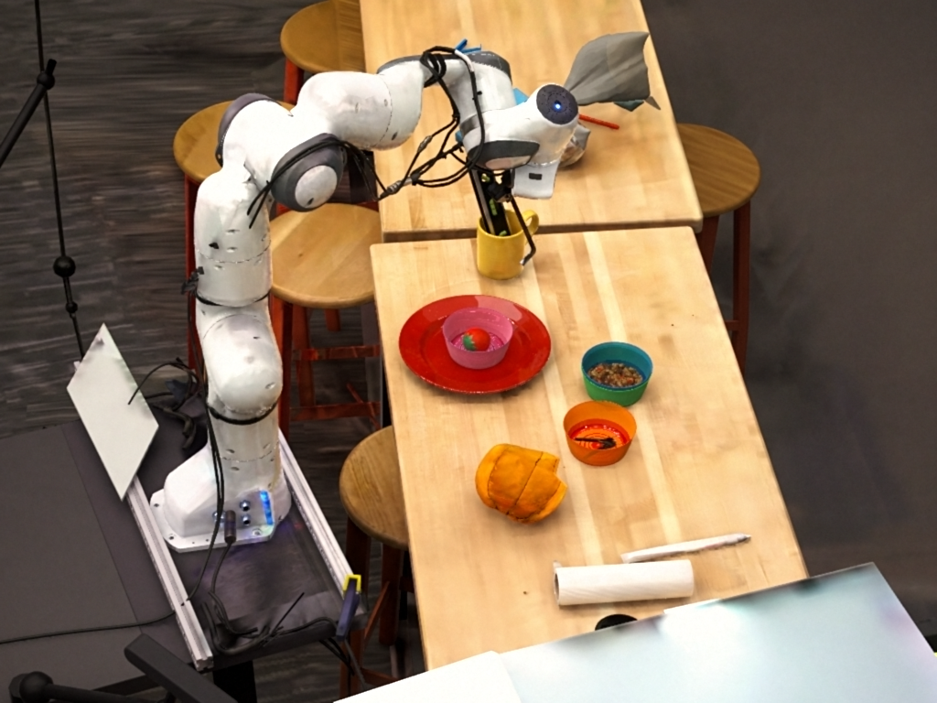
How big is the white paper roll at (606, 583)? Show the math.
True size ≈ 20.8 cm
Edges: (553, 583), (693, 583)
Size in the image = 693 - 553 = 140 px
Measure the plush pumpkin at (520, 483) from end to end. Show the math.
True size ≈ 14.1 cm
Edges: (476, 471), (564, 496)
Size in the image = √((564 - 476)² + (496 - 471)²) = 91 px
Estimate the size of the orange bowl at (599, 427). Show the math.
True size ≈ 11.2 cm
Edges: (565, 433), (634, 433)
Size in the image = 634 - 565 = 69 px
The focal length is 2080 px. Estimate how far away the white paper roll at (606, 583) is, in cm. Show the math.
Depth = focal length × true size / size in the image = 2080 × 20.8 / 140 = 309.0 cm
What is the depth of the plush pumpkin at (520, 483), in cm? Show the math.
Depth = focal length × true size / size in the image = 2080 × 14.1 / 91 = 322.3 cm
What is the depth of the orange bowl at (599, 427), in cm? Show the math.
Depth = focal length × true size / size in the image = 2080 × 11.2 / 69 = 337.6 cm
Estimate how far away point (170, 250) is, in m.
5.256
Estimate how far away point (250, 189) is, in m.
2.928
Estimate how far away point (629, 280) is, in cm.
370.7
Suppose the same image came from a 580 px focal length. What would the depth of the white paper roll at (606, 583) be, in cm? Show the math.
Depth = focal length × true size / size in the image = 580 × 20.8 / 140 = 86.2 cm
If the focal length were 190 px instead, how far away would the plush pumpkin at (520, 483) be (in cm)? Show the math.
Depth = focal length × true size / size in the image = 190 × 14.1 / 91 = 29.4 cm
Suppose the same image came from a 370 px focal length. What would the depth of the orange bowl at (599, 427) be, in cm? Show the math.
Depth = focal length × true size / size in the image = 370 × 11.2 / 69 = 60.1 cm
